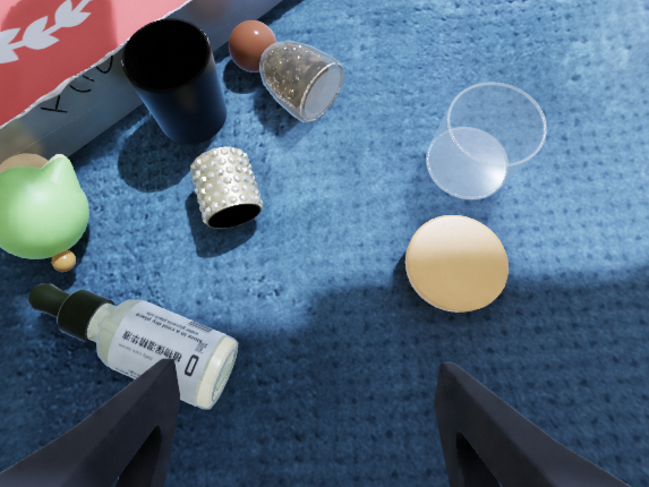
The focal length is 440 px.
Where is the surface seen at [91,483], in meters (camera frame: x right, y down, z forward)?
(-0.035, 0.036, 0.066)

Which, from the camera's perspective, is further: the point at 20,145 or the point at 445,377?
the point at 20,145

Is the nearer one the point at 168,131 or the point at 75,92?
the point at 75,92

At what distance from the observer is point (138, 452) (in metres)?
0.093

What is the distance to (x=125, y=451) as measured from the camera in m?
0.077

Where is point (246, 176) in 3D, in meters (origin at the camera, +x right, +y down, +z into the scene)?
(-0.032, -0.028, 0.179)

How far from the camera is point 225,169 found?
176 mm

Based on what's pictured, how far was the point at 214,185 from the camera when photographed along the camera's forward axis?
0.571ft

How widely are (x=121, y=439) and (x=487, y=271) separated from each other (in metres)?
0.144

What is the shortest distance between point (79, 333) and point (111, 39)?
6.05 inches

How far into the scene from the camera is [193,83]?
0.166m

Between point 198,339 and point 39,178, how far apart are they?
0.090 meters

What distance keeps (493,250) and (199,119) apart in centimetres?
13.3

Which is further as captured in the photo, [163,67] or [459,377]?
[163,67]

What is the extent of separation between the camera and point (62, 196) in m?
0.167

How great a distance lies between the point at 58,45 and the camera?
0.217 metres

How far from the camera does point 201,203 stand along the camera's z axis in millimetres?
177
